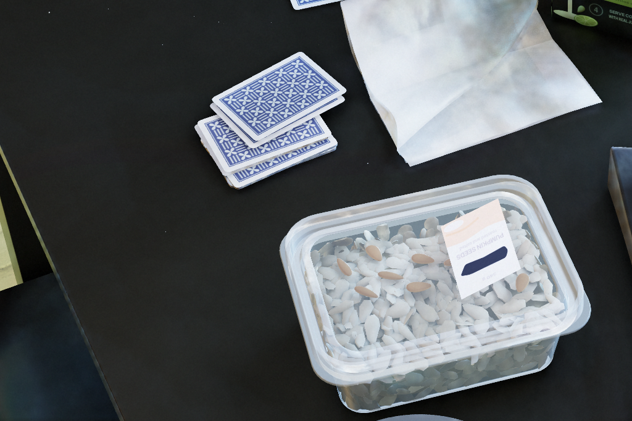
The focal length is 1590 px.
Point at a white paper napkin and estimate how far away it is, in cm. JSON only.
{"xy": [490, 29], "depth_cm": 129.5}
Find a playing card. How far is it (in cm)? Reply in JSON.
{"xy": [225, 145], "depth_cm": 121.5}
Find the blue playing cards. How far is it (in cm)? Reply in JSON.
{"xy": [251, 99], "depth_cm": 124.8}
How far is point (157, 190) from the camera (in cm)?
119.2
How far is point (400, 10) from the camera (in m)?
1.28
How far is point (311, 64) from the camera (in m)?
1.28
